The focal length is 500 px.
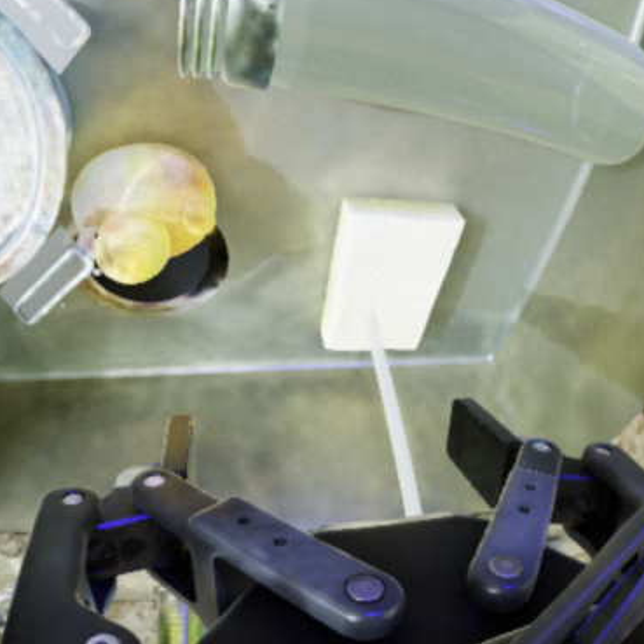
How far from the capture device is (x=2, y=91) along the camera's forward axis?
159 mm

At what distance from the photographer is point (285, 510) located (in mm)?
302

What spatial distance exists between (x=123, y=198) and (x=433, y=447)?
264 mm

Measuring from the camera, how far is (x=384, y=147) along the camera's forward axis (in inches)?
10.16

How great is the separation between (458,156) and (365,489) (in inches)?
8.54

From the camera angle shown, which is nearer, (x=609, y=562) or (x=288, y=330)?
(x=609, y=562)

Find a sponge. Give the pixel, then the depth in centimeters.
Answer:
[402, 239], 28.0 centimeters

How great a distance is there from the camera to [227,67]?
0.16 meters

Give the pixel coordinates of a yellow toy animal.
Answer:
(117, 206)

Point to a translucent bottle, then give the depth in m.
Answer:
(482, 37), 0.154 m

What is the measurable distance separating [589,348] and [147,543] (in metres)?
0.28

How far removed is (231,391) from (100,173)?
0.20 metres

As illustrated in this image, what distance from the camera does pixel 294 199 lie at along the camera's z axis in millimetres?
277

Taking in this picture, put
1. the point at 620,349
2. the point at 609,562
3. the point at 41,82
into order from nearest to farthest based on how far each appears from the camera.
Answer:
the point at 609,562, the point at 41,82, the point at 620,349

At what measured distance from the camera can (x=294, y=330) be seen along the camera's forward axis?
35.8cm

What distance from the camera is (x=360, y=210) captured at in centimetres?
26.8

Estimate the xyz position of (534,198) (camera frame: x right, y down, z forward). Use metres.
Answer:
(0.136, -0.080, 0.292)

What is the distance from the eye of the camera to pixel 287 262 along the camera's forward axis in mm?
311

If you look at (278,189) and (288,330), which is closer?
(278,189)

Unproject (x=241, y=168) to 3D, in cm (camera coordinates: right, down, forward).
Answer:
(-4.1, -8.3, 25.6)
